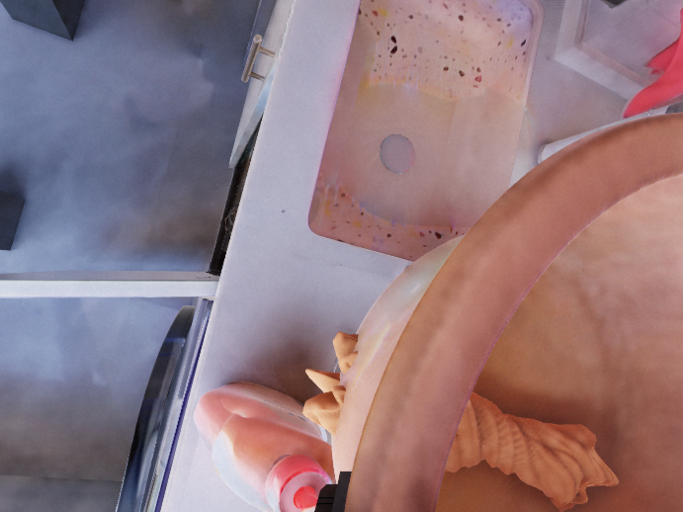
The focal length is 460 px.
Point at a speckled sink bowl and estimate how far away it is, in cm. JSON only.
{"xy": [465, 37], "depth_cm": 82.6}
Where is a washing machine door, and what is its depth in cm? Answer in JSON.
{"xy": [134, 477], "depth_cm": 71.0}
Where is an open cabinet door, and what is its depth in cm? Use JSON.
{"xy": [88, 289], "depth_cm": 53.9}
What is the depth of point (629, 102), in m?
0.695
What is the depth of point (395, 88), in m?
0.774
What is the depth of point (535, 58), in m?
0.735
